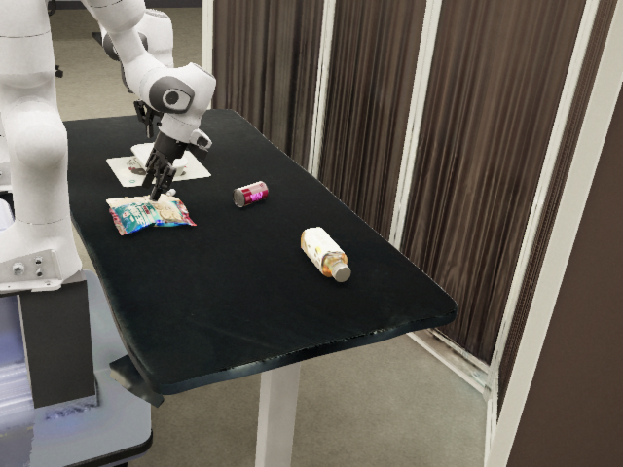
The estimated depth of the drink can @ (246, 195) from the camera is 1.91m.
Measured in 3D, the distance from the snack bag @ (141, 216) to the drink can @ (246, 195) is 0.29m.
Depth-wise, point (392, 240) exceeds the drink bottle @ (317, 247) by 0.99m.
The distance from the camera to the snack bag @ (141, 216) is 1.76m.
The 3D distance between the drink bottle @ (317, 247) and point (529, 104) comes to 0.82m.
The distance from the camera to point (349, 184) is 2.81m.
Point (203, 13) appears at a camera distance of 2.74m.
